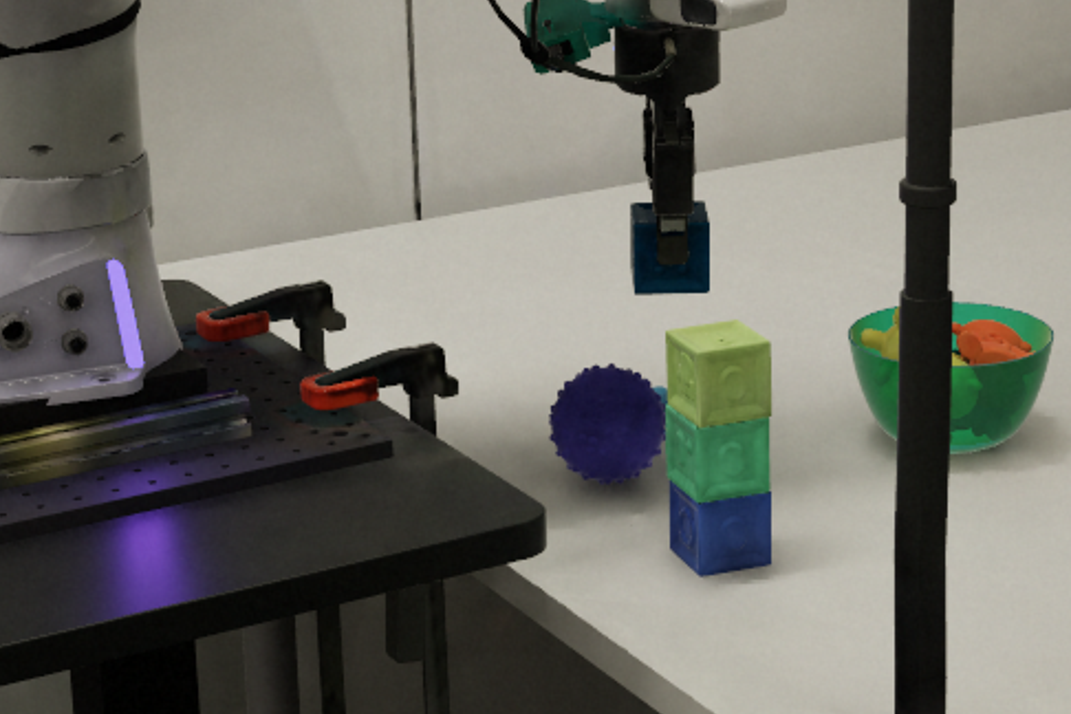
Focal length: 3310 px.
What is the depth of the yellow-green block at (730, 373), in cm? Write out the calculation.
True span: about 7.2 cm
Endpoints: (668, 373), (770, 373)
Apparent span = 770 - 668 = 102 px
Distance from the camera = focal length * true span / apparent span = 3310 * 7.2 / 102 = 233.6 cm
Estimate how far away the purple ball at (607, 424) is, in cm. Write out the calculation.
True span: about 8.5 cm
Endpoints: (607, 365), (607, 484)
Apparent span = 484 - 365 = 119 px
Distance from the camera = focal length * true span / apparent span = 3310 * 8.5 / 119 = 236.4 cm
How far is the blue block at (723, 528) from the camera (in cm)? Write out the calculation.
True span: about 7.2 cm
Endpoints: (669, 528), (770, 528)
Apparent span = 770 - 669 = 101 px
Distance from the camera = focal length * true span / apparent span = 3310 * 7.2 / 101 = 236.0 cm
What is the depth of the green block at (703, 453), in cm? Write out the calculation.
True span: about 7.4 cm
Endpoints: (665, 453), (769, 453)
Apparent span = 769 - 665 = 104 px
Distance from the camera = focal length * true span / apparent span = 3310 * 7.4 / 104 = 235.5 cm
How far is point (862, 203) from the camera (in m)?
3.070
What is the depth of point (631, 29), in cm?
232.0
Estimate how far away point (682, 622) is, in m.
2.159
